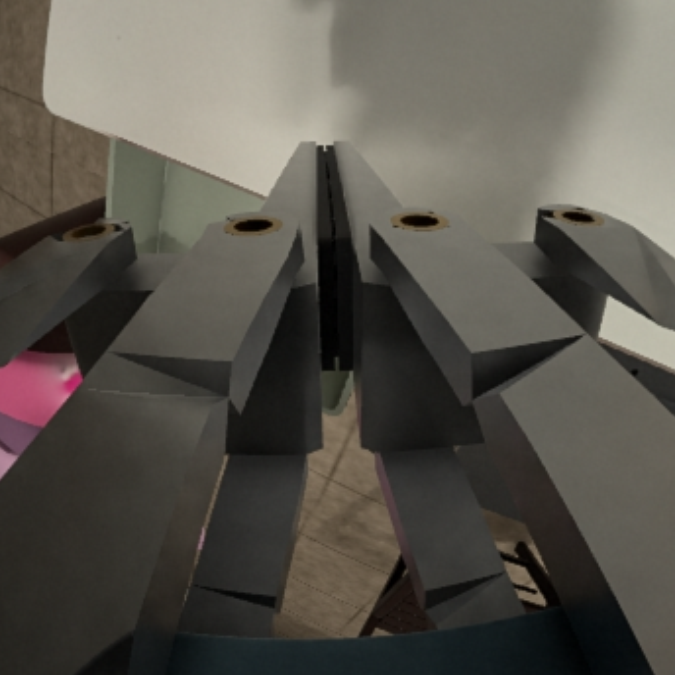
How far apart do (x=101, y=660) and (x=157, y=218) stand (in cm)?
39.2

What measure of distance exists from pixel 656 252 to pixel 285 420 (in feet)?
0.140

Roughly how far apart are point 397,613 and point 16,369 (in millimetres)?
953

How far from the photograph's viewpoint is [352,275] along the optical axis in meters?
0.062

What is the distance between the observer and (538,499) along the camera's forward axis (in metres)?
0.020

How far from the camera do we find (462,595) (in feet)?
0.139

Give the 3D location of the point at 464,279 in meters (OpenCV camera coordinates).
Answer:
(0.010, -0.004, 0.036)

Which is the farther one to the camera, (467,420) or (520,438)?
(467,420)

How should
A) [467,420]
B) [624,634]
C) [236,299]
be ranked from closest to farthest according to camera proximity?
[624,634], [236,299], [467,420]

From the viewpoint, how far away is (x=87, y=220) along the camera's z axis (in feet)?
1.049

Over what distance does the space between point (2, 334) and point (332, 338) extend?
0.140 ft

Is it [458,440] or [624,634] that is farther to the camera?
[458,440]

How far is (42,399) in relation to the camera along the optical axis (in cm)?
28.2

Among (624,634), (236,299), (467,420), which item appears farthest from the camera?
(467,420)

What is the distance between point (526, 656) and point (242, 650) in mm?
11

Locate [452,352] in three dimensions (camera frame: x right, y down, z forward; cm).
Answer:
(0.7, 0.1, 3.1)

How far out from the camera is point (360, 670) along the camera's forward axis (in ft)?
0.055

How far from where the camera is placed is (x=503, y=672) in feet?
0.053

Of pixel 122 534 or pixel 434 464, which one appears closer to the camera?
pixel 122 534

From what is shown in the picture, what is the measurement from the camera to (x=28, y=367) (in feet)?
0.886

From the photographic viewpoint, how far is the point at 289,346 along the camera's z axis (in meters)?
0.049

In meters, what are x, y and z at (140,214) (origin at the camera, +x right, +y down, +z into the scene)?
(-0.152, -0.090, 0.345)
